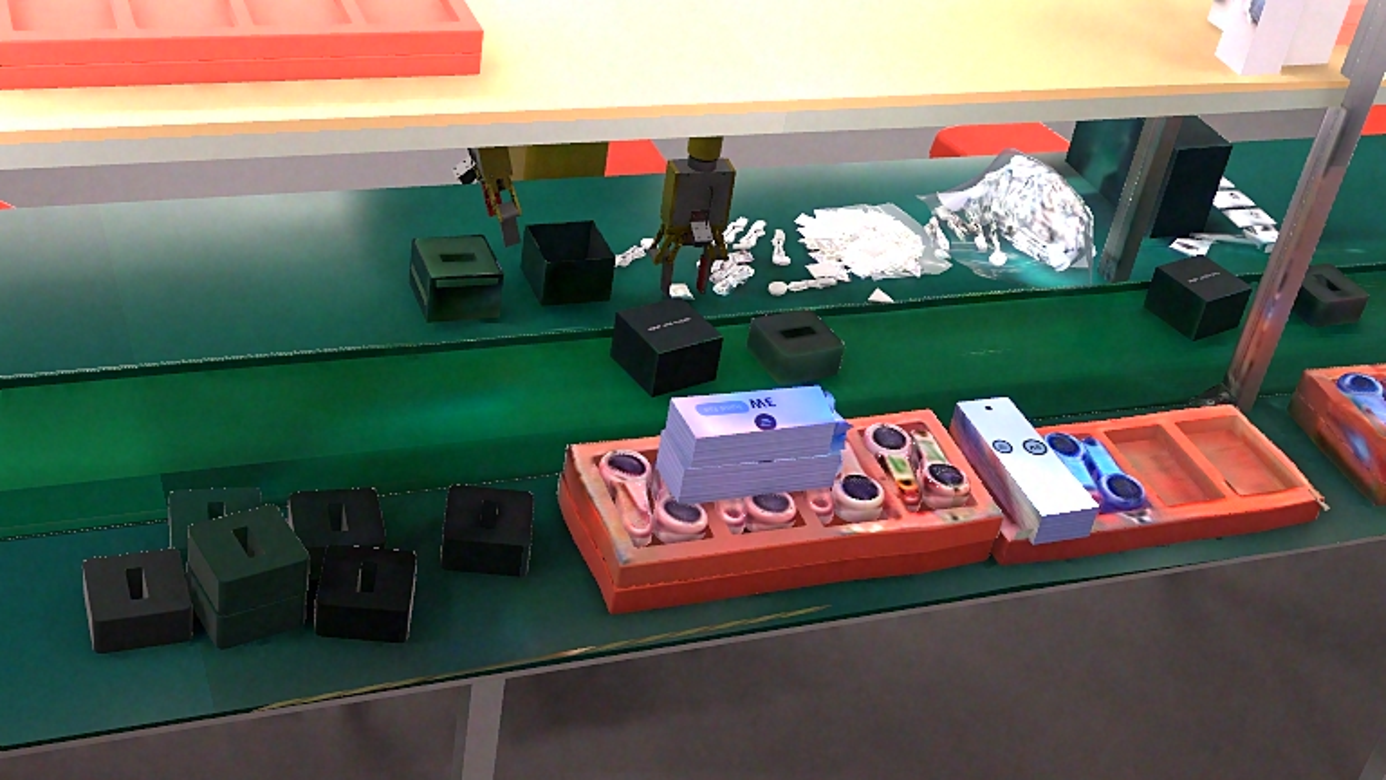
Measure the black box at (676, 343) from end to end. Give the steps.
Physical span ~ 15.7 cm
Endpoints: (614, 359), (719, 333)
Apparent span = sqrt((719 - 614)**2 + (359 - 333)**2) = 108 px
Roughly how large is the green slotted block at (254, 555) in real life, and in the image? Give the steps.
Physical span ~ 12.0 cm
Endpoints: (195, 573), (300, 543)
Apparent span = sqrt((300 - 195)**2 + (573 - 543)**2) = 109 px
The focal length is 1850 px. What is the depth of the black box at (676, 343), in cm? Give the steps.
Depth = focal length * physical span / apparent span = 1850 * 15.7 / 108 = 268.9 cm
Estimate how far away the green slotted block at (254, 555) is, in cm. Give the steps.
Depth = focal length * physical span / apparent span = 1850 * 12.0 / 109 = 203.7 cm
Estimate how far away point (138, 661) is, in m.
2.01
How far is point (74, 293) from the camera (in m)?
2.53
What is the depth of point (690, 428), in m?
2.19
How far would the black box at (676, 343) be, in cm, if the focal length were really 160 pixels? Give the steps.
Depth = focal length * physical span / apparent span = 160 * 15.7 / 108 = 23.3 cm
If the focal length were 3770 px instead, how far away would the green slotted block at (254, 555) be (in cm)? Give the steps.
Depth = focal length * physical span / apparent span = 3770 * 12.0 / 109 = 415.0 cm
